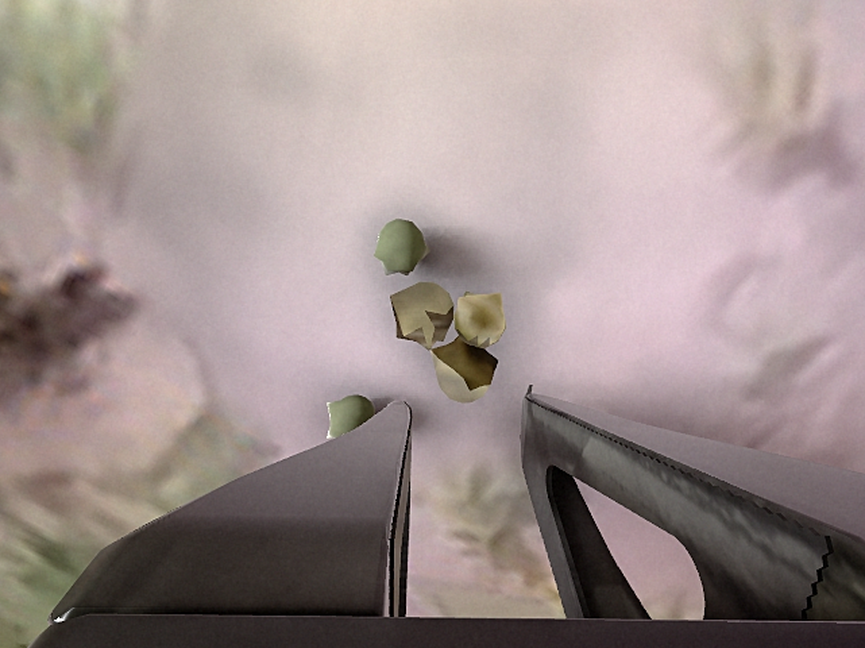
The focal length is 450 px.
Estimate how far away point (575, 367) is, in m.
0.118
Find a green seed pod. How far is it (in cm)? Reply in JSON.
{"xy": [409, 249], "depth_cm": 9.6}
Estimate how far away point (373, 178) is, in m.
0.103
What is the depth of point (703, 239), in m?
0.107
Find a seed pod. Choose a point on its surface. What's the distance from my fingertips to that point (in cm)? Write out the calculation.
Where the fingertips would meet: pixel (465, 423), depth ≈ 10.2 cm
Seed pod: pixel (466, 365), depth ≈ 10.4 cm
Forward = object depth - fingertip depth = 10.4 - 10.2 = 0.2 cm
Right of the fingertips ≈ 0.1 cm
Down from the fingertips ≈ -1.3 cm
Straight-line distance = √(forward² + right² + down²) = √(0.2² + 0.1² + (-1.3)²) = 1.3 cm
